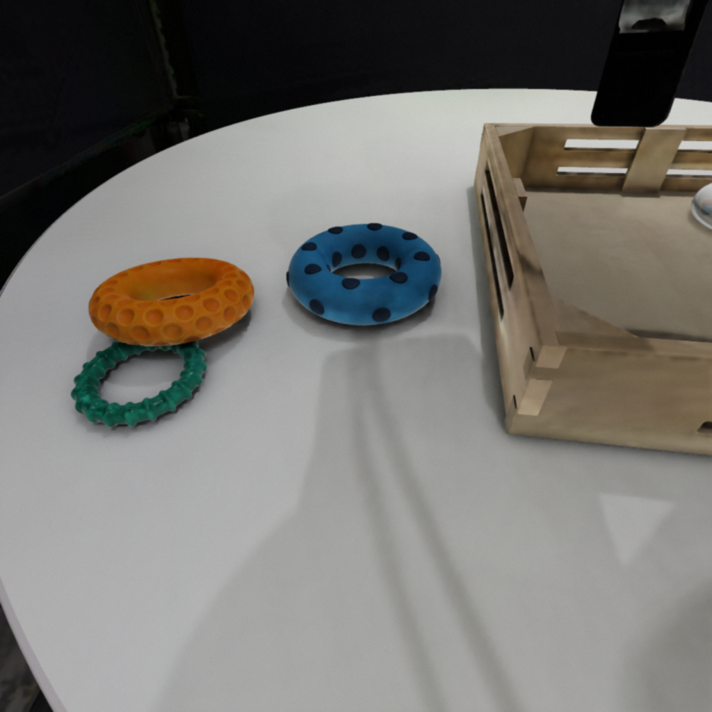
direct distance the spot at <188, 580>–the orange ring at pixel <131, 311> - 12.9 centimetres
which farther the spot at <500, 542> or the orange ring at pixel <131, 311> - the orange ring at pixel <131, 311>
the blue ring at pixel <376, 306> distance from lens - 22.9 centimetres
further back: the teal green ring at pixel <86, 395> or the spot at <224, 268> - the spot at <224, 268>
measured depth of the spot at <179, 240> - 33.4 centimetres
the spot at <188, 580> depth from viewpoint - 14.6 centimetres
